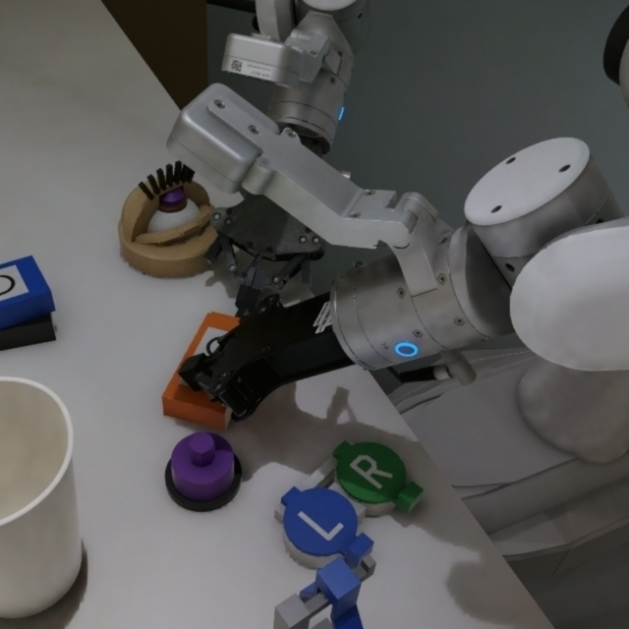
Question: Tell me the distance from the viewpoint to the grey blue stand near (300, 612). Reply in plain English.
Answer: In this image, the depth of the grey blue stand near (300, 612) is roughly 283 mm.

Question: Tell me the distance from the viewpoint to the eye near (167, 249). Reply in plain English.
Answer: In this image, the depth of the eye near (167, 249) is roughly 598 mm.

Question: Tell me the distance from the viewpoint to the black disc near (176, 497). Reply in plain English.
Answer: In this image, the depth of the black disc near (176, 497) is roughly 457 mm.

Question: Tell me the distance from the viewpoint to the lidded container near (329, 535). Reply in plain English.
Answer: In this image, the depth of the lidded container near (329, 535) is roughly 436 mm.

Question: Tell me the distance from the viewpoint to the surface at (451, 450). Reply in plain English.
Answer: In this image, the depth of the surface at (451, 450) is roughly 1055 mm.

